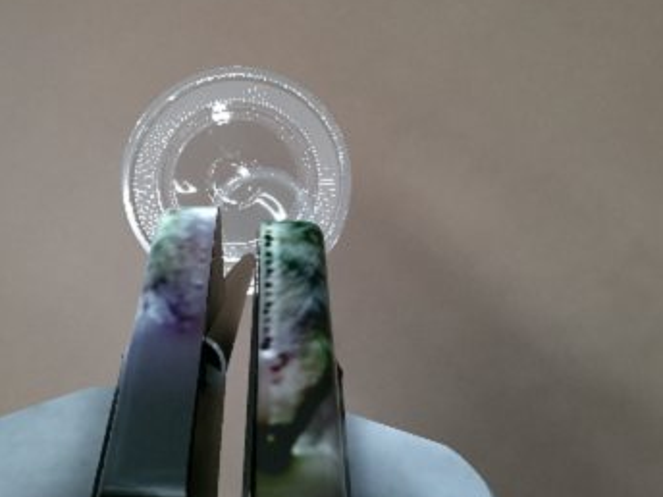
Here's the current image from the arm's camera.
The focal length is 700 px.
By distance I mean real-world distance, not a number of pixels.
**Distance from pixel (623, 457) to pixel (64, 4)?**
Pixel (64, 4) and pixel (623, 457) are 45.5 centimeters apart.

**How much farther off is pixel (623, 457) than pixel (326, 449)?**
Relative to the camera, pixel (623, 457) is deeper than pixel (326, 449) by 38.6 centimeters.

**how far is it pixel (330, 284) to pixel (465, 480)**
A string stretched from pixel (330, 284) to pixel (465, 480) would measure 38.8 centimeters.

